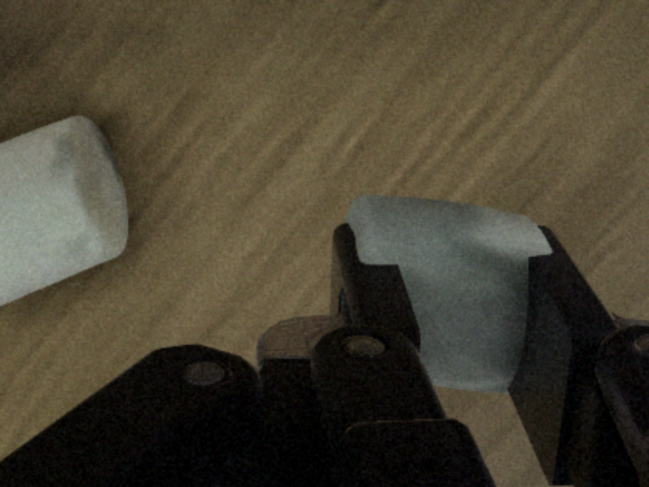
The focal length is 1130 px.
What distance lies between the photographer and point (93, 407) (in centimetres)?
11.2

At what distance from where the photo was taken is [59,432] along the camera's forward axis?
0.352 ft

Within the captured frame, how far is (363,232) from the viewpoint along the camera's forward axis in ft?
0.51

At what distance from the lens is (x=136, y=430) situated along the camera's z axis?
0.356ft

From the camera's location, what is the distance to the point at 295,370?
5.18 inches

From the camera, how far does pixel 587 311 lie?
14.2 cm

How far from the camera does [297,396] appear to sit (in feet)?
0.41

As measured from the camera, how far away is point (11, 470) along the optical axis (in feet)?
0.33

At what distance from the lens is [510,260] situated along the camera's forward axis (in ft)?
0.51
